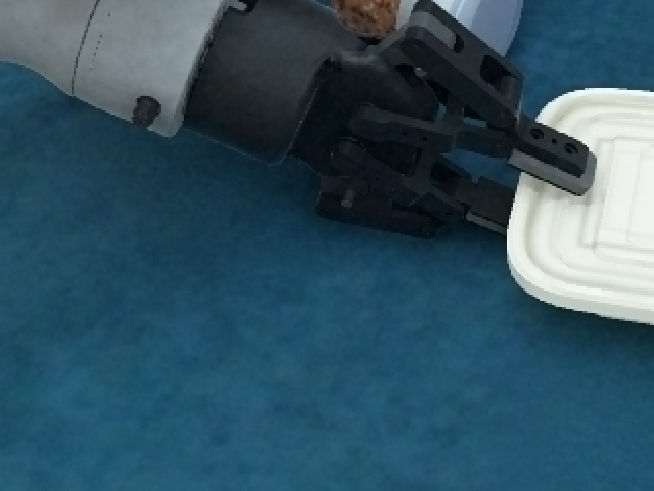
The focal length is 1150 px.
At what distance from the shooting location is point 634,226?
489 millimetres

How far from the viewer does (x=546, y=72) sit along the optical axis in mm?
613

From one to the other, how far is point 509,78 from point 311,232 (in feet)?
0.442

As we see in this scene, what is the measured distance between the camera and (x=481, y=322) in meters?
0.517

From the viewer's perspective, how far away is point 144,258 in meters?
0.561

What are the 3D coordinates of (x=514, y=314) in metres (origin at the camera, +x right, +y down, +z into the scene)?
(0.083, 0.030, 0.518)

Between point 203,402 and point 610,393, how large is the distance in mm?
172

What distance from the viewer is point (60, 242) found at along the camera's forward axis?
0.573 metres

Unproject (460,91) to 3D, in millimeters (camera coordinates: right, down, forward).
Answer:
(54, -63, 464)

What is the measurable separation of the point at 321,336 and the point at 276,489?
0.247 ft

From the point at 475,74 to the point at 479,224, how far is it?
0.297 ft

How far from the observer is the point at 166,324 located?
0.534 m

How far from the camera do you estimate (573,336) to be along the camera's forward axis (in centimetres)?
50.8

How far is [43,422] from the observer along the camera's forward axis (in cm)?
50.8

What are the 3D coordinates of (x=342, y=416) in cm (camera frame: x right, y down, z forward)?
(0.6, 7.1, 49.5)

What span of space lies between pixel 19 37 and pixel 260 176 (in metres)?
0.158

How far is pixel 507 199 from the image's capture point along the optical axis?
532 millimetres

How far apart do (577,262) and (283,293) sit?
0.452 feet
